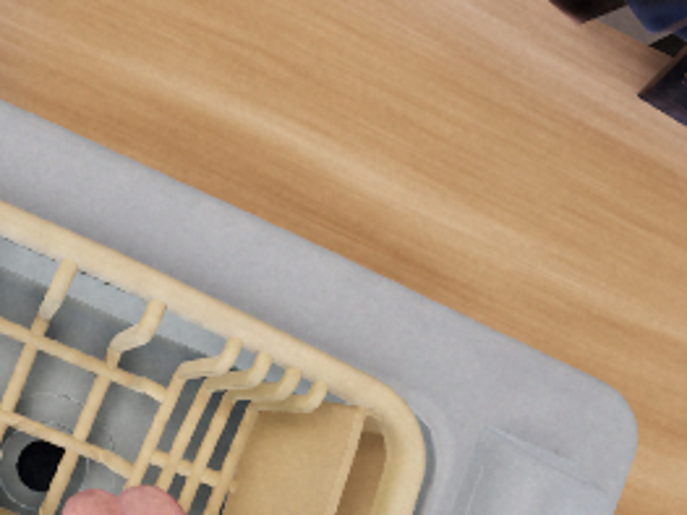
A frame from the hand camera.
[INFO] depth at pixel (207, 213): 0.19 m
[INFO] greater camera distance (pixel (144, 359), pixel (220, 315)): Pixel (144, 359)
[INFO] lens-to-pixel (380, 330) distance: 0.21 m
